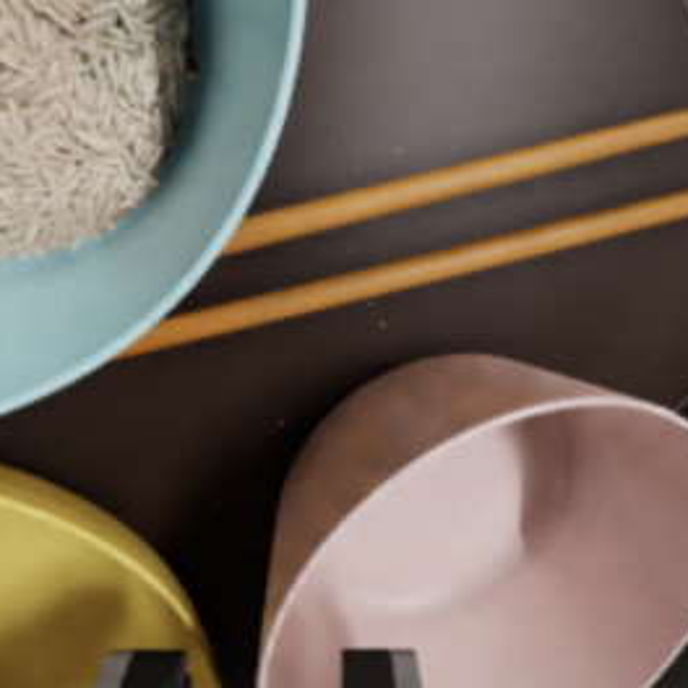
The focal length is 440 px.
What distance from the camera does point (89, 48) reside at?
6.7cm

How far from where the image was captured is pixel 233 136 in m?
0.062

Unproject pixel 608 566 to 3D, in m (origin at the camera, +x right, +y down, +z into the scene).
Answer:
(0.080, 0.065, 0.150)

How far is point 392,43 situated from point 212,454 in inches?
4.53

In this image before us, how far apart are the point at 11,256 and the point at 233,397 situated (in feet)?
0.198

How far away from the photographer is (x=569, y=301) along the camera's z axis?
139mm

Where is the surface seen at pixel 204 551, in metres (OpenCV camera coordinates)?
(-0.043, 0.059, 0.139)

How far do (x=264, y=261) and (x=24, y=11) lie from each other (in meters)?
0.063

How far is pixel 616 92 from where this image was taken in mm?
114

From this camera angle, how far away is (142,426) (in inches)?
4.57

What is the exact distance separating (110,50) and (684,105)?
0.148 metres

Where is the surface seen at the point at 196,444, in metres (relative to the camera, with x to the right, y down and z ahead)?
(-0.042, 0.025, 0.123)

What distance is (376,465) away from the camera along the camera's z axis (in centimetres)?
8.7

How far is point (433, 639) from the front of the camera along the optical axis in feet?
0.529

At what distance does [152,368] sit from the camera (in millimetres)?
110

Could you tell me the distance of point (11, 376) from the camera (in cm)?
6.1
